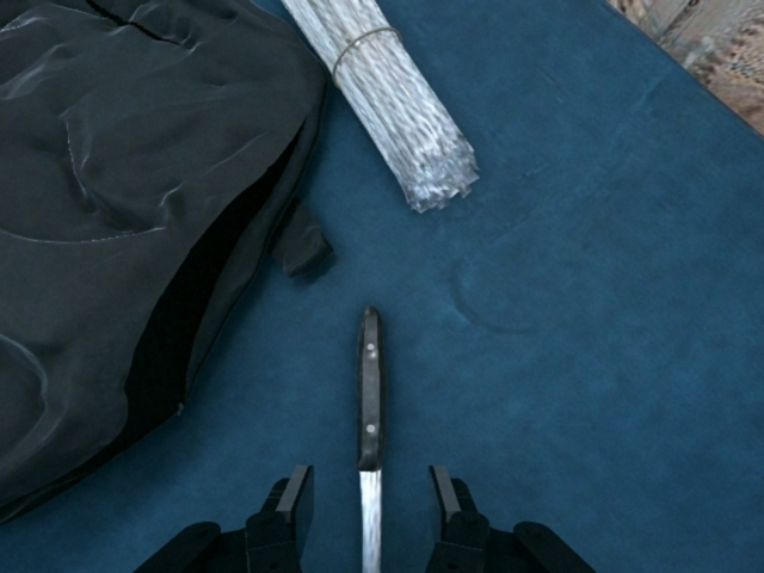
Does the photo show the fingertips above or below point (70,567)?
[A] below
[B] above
[B] above
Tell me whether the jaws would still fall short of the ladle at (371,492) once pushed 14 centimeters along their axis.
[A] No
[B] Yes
[A] No
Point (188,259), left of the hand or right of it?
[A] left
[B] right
[A] left
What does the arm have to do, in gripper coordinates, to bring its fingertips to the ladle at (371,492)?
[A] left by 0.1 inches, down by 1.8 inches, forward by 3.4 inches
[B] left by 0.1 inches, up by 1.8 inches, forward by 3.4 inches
[A] left by 0.1 inches, down by 1.8 inches, forward by 3.4 inches
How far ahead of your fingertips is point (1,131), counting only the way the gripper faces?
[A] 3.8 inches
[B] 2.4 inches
[A] 3.8 inches
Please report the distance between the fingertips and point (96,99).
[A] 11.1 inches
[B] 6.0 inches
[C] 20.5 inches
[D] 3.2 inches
[A] 11.1 inches
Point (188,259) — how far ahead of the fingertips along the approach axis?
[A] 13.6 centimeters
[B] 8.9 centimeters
[A] 13.6 centimeters
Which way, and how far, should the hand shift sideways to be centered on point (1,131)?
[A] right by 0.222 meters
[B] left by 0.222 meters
[B] left by 0.222 meters
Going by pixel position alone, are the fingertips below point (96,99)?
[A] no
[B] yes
[B] yes
